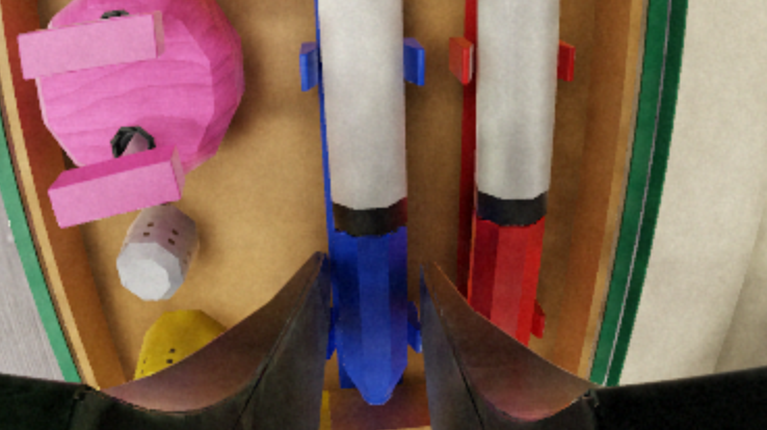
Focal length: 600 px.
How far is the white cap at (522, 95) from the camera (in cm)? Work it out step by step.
True size ≈ 1.8 cm
Edges: (476, 94), (554, 96)
Size in pixels = sqrt((554 - 476)^2 + (96 - 94)^2) = 78 px
Distance from the camera = focal length * true size / size in pixels = 600 * 1.8 / 78 = 13.8 cm
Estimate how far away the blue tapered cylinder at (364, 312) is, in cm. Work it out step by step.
True size ≈ 1.7 cm
Edges: (339, 312), (406, 312)
Size in pixels = 406 - 339 = 67 px
Distance from the camera = focal length * true size / size in pixels = 600 * 1.7 / 67 = 15.2 cm
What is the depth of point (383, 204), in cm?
13.1
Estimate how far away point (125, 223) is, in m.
0.142
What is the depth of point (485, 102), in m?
0.130
